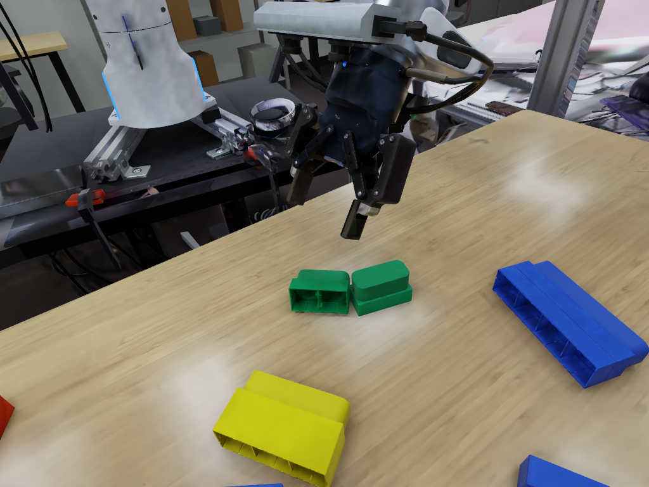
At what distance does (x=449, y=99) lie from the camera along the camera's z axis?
34.6 cm

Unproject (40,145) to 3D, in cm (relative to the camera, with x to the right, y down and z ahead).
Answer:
(-62.6, -21.6, 82.9)

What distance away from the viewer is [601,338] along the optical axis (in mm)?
323

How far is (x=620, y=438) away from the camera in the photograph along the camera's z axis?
290 millimetres

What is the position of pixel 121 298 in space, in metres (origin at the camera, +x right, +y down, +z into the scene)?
(-0.246, 0.067, 0.456)

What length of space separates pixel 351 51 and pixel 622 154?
0.557 m

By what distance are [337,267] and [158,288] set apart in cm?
22.3

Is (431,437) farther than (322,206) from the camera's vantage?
No

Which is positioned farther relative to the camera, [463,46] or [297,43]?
[297,43]

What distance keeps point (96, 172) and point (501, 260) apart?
61.4cm

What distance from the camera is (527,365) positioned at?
0.344m

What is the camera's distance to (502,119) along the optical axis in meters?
0.772

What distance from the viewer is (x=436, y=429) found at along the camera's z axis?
30.7 centimetres

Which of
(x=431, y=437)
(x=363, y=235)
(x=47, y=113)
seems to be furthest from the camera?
(x=47, y=113)

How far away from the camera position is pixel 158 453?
31.0 cm

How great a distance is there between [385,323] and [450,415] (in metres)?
0.108

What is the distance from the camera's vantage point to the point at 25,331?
0.427 meters
